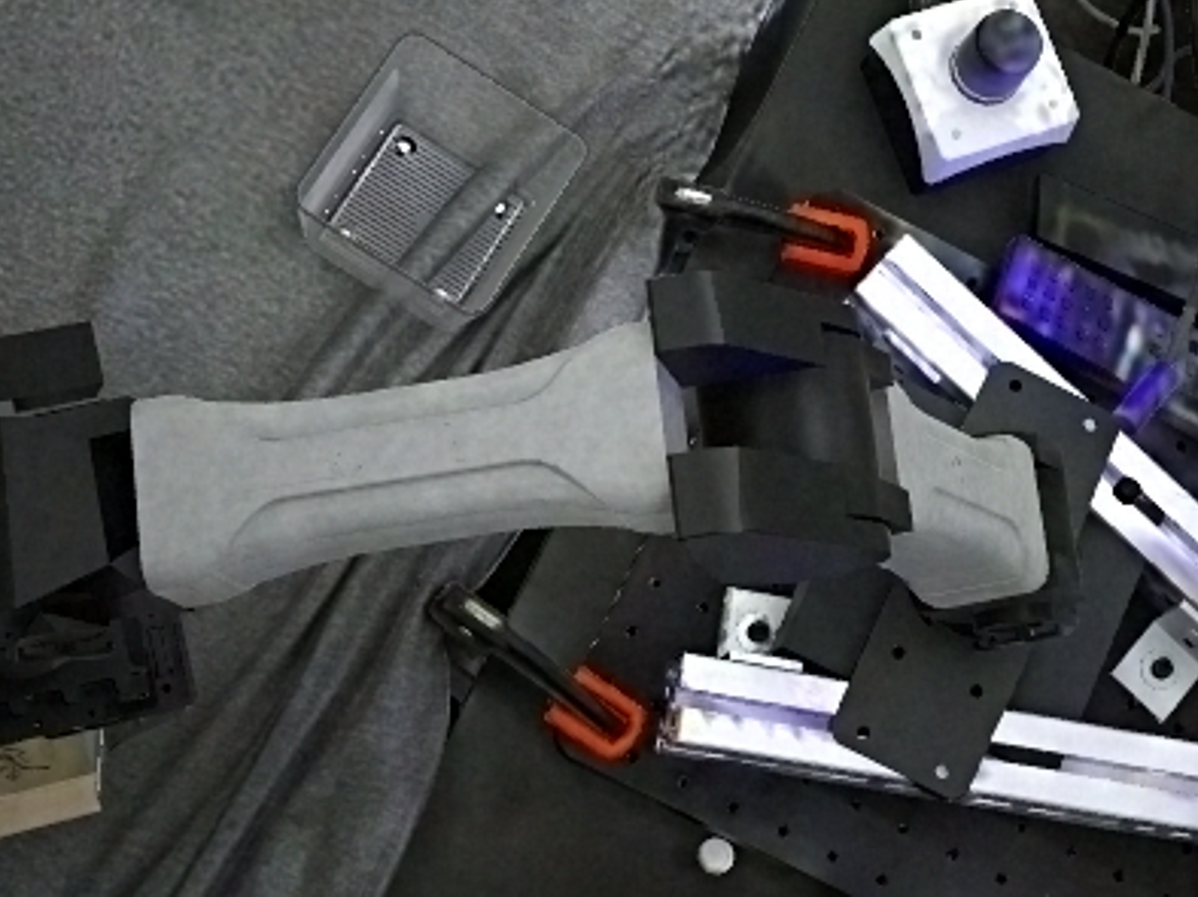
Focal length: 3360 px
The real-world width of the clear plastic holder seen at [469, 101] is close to 0.10m.
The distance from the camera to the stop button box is 1.62m.
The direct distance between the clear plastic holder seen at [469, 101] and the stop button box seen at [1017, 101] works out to 0.26m.
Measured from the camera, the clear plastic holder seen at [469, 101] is 1.55m away.
